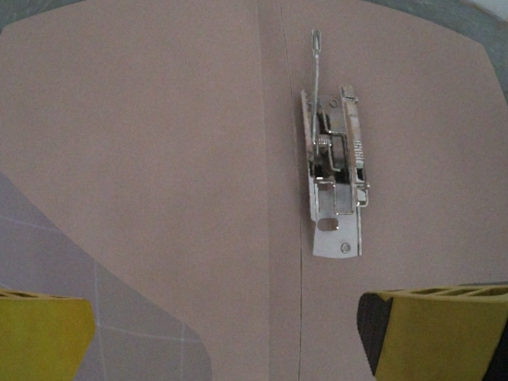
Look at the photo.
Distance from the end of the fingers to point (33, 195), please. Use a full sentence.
From the end effector fingertips to point (33, 195) it is 14.6 centimeters.
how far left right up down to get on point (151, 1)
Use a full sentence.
To face point (151, 1) head-on, the hand should translate 5.9 centimeters to the left and 17.8 centimeters up.
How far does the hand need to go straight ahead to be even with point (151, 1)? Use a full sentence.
Along the tool axis, point (151, 1) sits beyond the tool tip by 9.8 centimeters.
